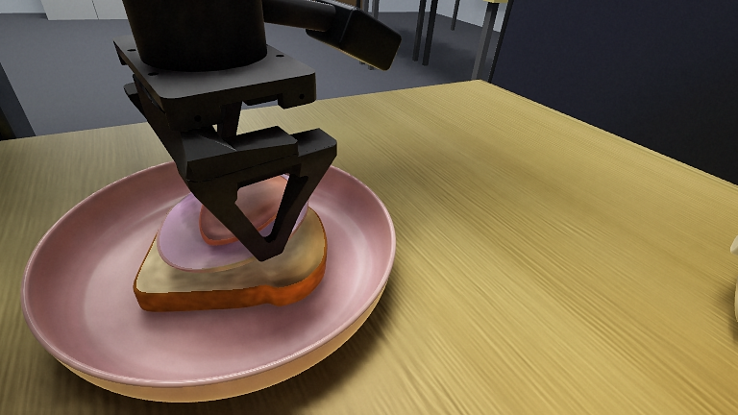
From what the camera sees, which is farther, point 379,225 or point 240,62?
point 379,225

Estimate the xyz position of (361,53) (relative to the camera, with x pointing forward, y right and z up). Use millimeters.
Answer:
(209, -4, 87)

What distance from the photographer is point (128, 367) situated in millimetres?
180

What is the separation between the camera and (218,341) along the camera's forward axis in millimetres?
197

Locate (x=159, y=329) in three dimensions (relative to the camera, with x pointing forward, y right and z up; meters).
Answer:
(0.200, -0.112, -0.066)

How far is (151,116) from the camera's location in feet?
0.558

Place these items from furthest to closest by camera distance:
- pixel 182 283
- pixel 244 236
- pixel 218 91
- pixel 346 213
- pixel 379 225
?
1. pixel 346 213
2. pixel 379 225
3. pixel 182 283
4. pixel 244 236
5. pixel 218 91

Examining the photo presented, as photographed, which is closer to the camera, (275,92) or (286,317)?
(275,92)

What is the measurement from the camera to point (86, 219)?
0.784 ft

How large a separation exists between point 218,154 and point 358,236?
5.74 inches

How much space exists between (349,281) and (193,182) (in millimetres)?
124

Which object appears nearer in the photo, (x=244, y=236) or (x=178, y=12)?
(x=178, y=12)

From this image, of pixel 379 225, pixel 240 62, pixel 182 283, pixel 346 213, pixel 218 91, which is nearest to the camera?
pixel 218 91

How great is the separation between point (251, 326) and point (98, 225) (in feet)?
0.435

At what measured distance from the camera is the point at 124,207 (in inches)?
10.39

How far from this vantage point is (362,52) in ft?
0.686

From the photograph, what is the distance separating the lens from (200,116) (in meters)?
0.143

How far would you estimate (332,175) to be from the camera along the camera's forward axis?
30.0 centimetres

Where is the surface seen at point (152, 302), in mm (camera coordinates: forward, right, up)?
(203, -118, -52)

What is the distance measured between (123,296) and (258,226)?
88 mm

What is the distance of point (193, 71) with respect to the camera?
0.157 meters

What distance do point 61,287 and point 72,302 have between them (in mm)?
11

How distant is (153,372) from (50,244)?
101 mm
